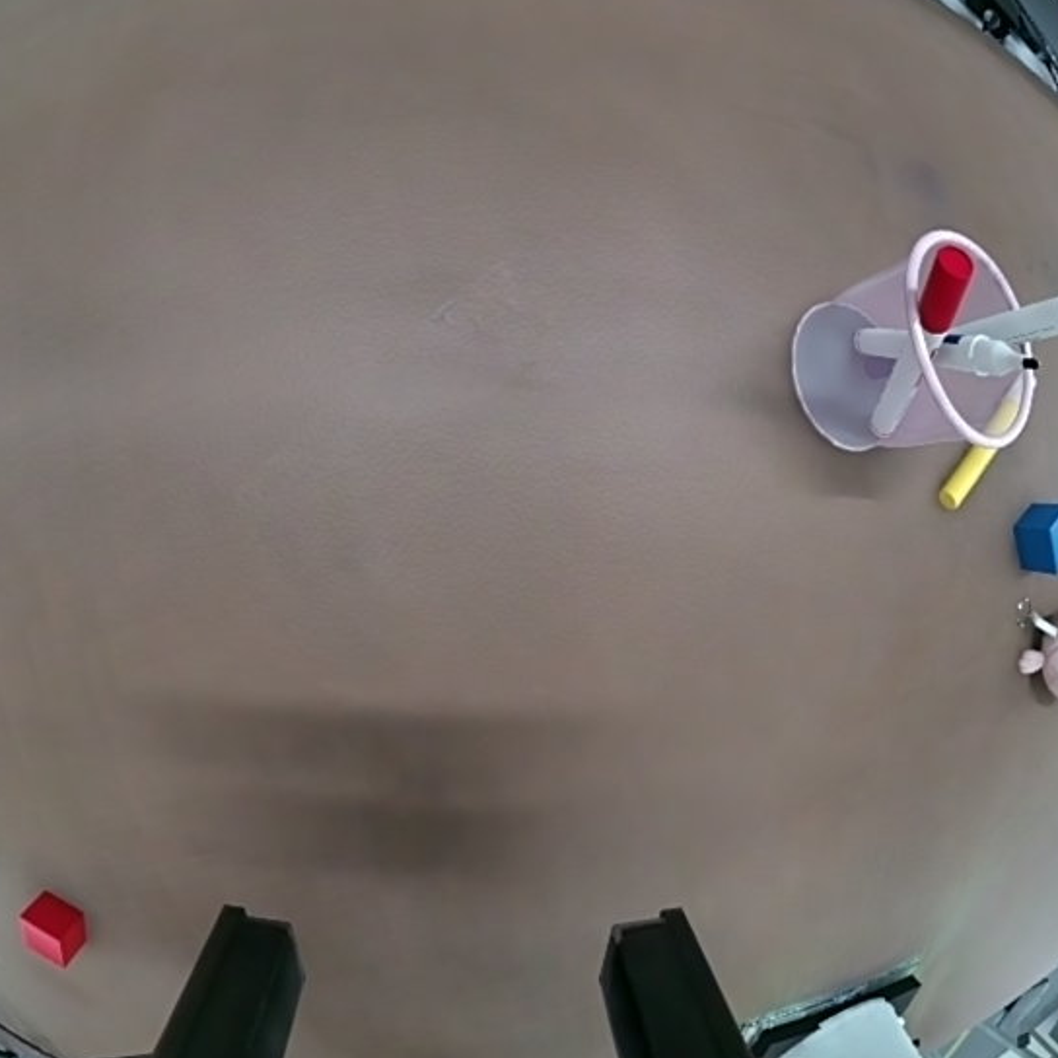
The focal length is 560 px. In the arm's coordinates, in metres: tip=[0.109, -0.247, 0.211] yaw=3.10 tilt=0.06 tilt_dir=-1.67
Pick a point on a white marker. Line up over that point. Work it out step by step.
White marker: pixel (963, 347)
Where the gripper would land: (453, 701)
Offset right in the picture ≈ 0.187 m
Offset up in the picture ≈ 0.152 m
Picture right, in the arm's axes = (cos(yaw), sin(yaw)) = (cos(3.10), sin(3.10)) = (-0.999, 0.042)
Picture up, in the arm's axes = (-sin(yaw), cos(yaw)) = (-0.042, -0.999)
Move = offset right * picture right + offset up * picture up = 0.187 * (-0.999, 0.042) + 0.152 * (-0.042, -0.999) = (-0.193, -0.144) m
Goal = tip + move = (0.109, -0.247) + (-0.193, -0.144) = (-0.084, -0.391) m
Distance to move = sqrt((-0.193)^2 + (-0.144)^2) = 0.241 m
Lined up before moving (within 0.02 m)? 0.241 >= 0.02, so no
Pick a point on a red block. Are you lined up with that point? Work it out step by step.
Red block: pixel (57, 936)
Where the gripper would land: (453, 701)
Offset right in the picture ≈ -0.255 m
Offset up in the picture ≈ -0.179 m
Picture right, in the arm's axes = (cos(yaw), sin(yaw)) = (cos(3.10), sin(3.10)) = (-0.999, 0.042)
Picture up, in the arm's axes = (-sin(yaw), cos(yaw)) = (-0.042, -0.999)
Move = offset right * picture right + offset up * picture up = -0.255 * (-0.999, 0.042) + (-0.179) * (-0.042, -0.999) = (0.262, 0.168) m
Goal = tip + move = (0.109, -0.247) + (0.262, 0.168) = (0.371, -0.079) m
Distance to move = sqrt(0.262^2 + 0.168^2) = 0.311 m
Lined up (within 0.02 m)? 0.311 >= 0.02, so no
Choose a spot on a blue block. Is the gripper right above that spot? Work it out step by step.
Blue block: pixel (1051, 522)
Where the gripper would land: (453, 701)
Offset right in the picture ≈ 0.380 m
Offset up in the picture ≈ 0.086 m
Picture right, in the arm's axes = (cos(yaw), sin(yaw)) = (cos(3.10), sin(3.10)) = (-0.999, 0.042)
Picture up, in the arm's axes = (-sin(yaw), cos(yaw)) = (-0.042, -0.999)
Move = offset right * picture right + offset up * picture up = 0.380 * (-0.999, 0.042) + 0.086 * (-0.042, -0.999) = (-0.383, -0.070) m
Goal = tip + move = (0.109, -0.247) + (-0.383, -0.070) = (-0.274, -0.317) m
Distance to move = sqrt((-0.383)^2 + (-0.070)^2) = 0.389 m
Lined up (within 0.02 m)? 0.389 >= 0.02, so no
